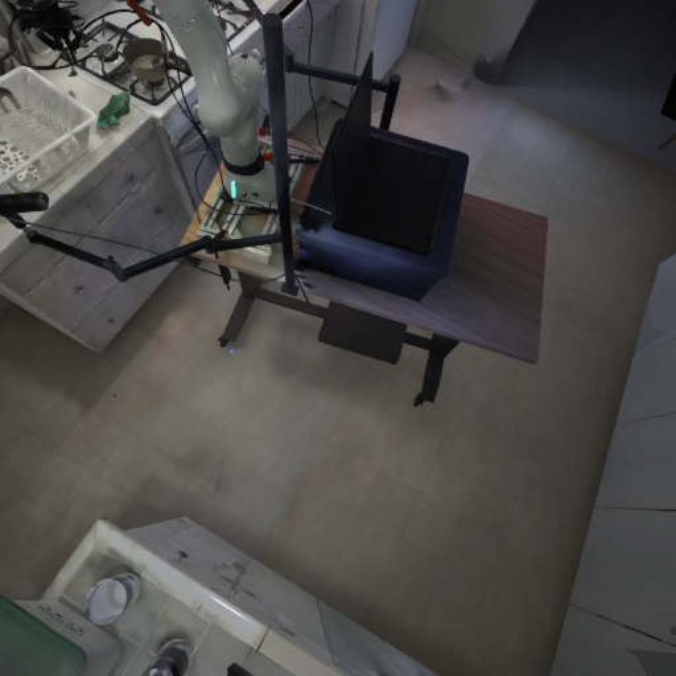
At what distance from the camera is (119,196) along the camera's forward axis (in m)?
1.541

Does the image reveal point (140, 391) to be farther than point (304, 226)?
Yes

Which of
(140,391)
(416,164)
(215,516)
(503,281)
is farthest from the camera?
(140,391)

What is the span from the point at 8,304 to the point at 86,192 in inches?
44.36

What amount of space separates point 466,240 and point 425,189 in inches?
12.41

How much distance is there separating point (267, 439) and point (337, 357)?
1.848 feet

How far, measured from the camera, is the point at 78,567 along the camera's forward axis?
94.3 centimetres

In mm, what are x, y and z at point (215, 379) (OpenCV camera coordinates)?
(-630, 215, 2064)

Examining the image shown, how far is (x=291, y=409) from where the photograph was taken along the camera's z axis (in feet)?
6.735

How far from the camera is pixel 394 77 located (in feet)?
3.901

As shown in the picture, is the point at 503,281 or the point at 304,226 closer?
the point at 304,226

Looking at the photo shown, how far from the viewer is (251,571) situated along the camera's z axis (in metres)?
1.468

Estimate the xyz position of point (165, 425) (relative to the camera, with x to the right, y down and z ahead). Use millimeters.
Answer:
(-842, 429, 1955)

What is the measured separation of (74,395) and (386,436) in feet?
5.105

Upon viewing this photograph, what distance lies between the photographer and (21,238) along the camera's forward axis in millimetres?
1251

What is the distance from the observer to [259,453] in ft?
6.428

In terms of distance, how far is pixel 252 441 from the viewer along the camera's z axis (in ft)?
6.481
